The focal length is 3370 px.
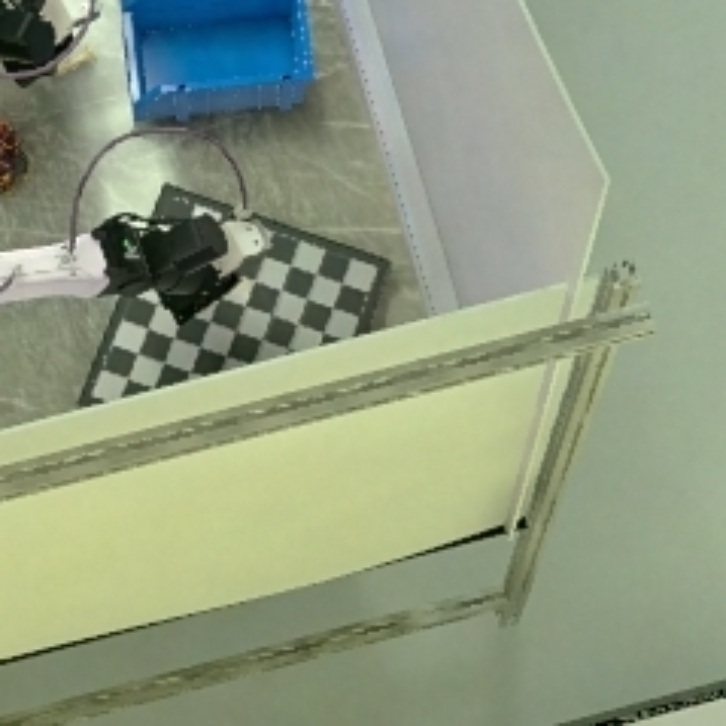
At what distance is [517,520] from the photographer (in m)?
4.340

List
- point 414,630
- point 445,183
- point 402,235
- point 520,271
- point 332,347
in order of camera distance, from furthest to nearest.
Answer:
1. point 414,630
2. point 402,235
3. point 445,183
4. point 520,271
5. point 332,347

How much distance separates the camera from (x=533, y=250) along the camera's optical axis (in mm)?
3547

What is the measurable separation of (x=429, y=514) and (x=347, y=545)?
0.110 m

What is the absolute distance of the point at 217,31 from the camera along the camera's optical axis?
14.573 ft

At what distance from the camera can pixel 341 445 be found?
3762 millimetres

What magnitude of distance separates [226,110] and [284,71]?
0.094m

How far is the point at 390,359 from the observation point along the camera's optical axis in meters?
3.502

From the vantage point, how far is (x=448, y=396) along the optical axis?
12.130 ft

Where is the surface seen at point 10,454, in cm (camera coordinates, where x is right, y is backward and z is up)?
(-36.0, -343.9, -9.3)

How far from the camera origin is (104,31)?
4.440 metres

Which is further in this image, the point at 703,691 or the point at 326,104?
the point at 703,691

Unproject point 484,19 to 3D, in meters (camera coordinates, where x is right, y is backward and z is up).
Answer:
(0.122, -3.367, 0.343)

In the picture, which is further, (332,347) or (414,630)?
(414,630)

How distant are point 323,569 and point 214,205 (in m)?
0.496

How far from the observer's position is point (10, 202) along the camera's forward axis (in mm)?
4364

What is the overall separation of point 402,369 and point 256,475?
382mm
